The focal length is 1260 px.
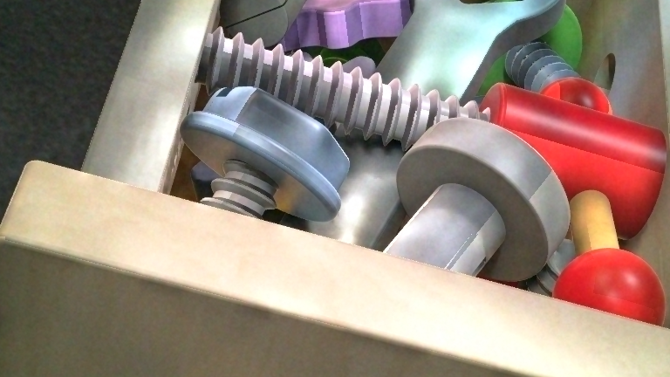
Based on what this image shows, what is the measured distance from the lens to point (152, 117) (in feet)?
0.72

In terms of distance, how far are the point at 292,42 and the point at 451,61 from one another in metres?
0.04

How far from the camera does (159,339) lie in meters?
0.14

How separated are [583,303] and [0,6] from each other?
189 mm

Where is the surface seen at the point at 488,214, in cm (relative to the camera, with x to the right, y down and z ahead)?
(2.8, 0.5, 23.1)

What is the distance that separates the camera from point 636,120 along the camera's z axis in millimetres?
274

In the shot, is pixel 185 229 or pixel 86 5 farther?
pixel 86 5

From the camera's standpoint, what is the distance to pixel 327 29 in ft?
0.95

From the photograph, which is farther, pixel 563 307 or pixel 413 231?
pixel 413 231

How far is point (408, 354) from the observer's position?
5.33 inches

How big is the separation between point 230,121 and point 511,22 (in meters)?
0.09

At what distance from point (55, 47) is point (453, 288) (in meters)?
0.21

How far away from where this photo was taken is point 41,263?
132 mm

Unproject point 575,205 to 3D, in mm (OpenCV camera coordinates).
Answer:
(47, 3, 246)

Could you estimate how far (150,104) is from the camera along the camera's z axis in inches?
8.72

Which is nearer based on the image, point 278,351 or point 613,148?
point 278,351

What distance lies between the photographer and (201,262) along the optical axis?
0.13 metres
